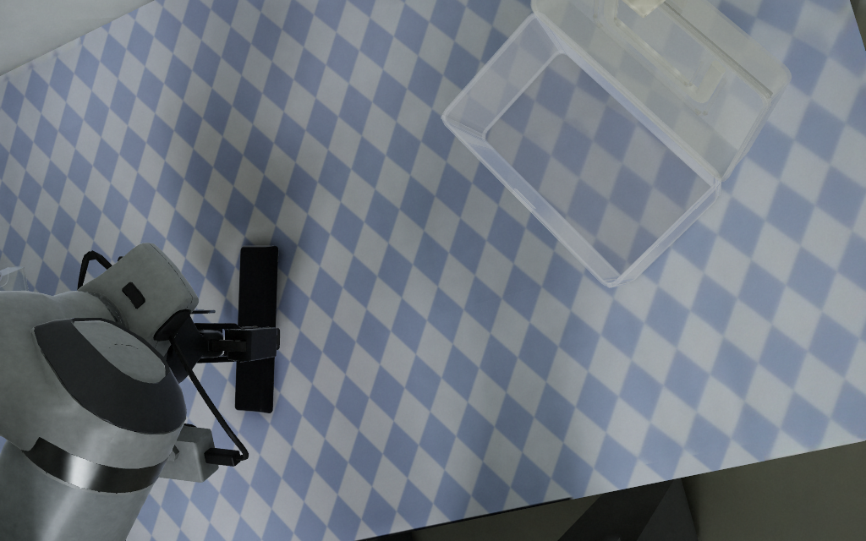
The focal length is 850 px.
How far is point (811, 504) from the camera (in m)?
1.321
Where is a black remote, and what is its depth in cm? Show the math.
Location: (254, 314)
Opposite edges: (239, 285), (277, 287)
Apparent span = √((277 − 239)² + (287 − 285)²) = 38 px
Real span ≈ 3.9 cm
Distance = focal length × real span ÷ apparent span = 850 × 3.9 ÷ 38 = 87.2 cm
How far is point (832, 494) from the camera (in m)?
1.310
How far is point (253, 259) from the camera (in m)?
0.849
